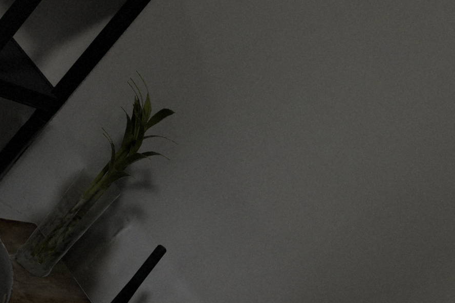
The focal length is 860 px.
the clear glass vase at 81,207 width (real): 0.07 metres
Euclidean distance the clear glass vase at 81,207 to the green plant stems at 137,121: 0.18 metres
